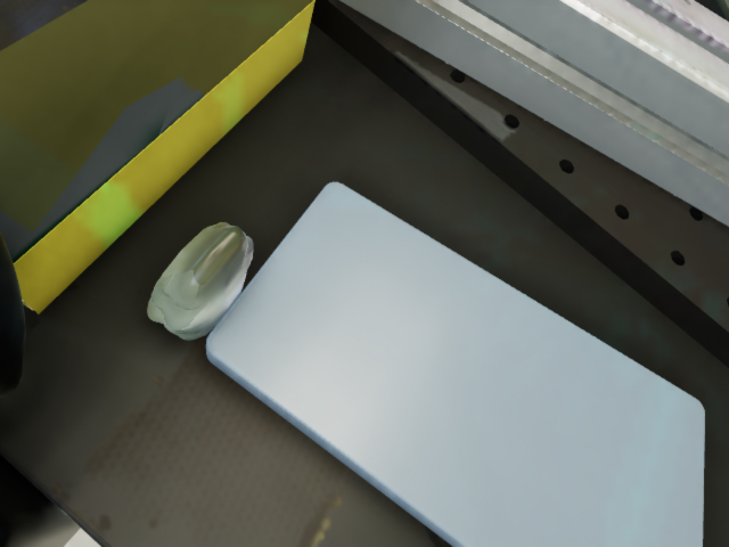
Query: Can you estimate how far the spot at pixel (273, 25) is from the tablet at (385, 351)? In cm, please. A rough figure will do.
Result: about 10 centimetres
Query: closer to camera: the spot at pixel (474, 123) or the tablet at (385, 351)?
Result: the tablet at (385, 351)
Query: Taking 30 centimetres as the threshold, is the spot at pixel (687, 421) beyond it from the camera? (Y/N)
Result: N
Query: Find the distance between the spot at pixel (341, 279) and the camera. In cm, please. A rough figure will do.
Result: about 13 centimetres
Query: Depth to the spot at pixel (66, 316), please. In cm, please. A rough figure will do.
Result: about 12 centimetres
